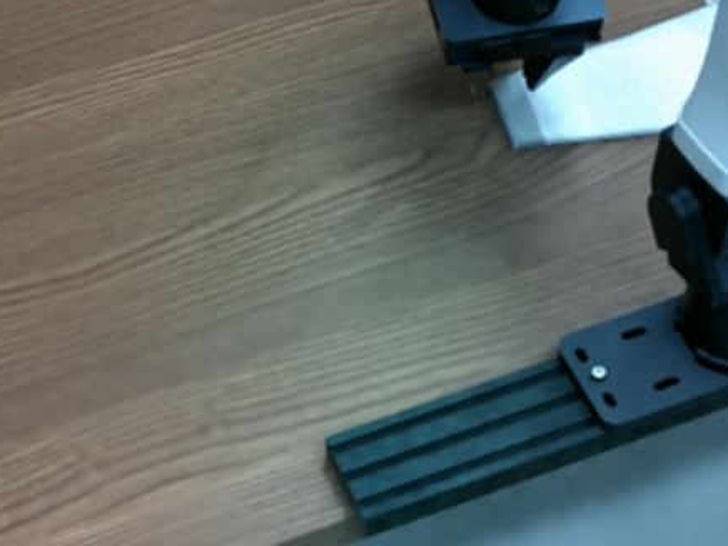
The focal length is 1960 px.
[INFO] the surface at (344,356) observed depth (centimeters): 117
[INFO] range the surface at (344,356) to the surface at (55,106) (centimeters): 29
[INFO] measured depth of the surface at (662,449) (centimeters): 202
